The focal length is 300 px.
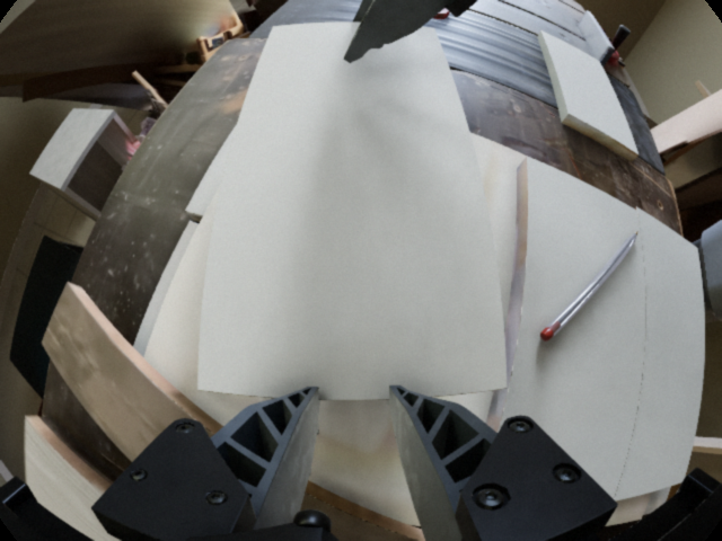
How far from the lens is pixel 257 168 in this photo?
0.129 metres

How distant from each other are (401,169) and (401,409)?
0.100 meters

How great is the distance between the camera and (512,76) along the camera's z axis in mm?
300

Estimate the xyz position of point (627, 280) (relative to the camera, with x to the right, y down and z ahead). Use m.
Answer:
(0.199, 0.007, 0.163)

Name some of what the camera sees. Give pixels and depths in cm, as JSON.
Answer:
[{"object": "white panel", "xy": [683, 375], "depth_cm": 14.0}, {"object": "clear pen", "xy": [580, 302], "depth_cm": 14.9}, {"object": "long wooden strip", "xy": [120, 369], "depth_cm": 13.7}]

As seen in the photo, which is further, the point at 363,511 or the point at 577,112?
the point at 577,112

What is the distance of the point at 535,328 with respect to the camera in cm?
15.2

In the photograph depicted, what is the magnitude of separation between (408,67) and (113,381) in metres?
0.268

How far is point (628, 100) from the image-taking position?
32.4cm

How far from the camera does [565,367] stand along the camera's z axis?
0.476ft

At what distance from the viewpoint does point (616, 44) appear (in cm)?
34.0

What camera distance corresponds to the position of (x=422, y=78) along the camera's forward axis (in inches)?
5.99

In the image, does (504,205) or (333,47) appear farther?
(504,205)

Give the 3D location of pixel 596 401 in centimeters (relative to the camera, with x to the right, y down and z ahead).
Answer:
(15.0, 8.4, 13.8)

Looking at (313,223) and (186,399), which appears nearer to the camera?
(313,223)

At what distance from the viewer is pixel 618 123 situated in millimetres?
268

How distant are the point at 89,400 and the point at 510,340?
0.271m

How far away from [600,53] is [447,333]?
63.5 centimetres
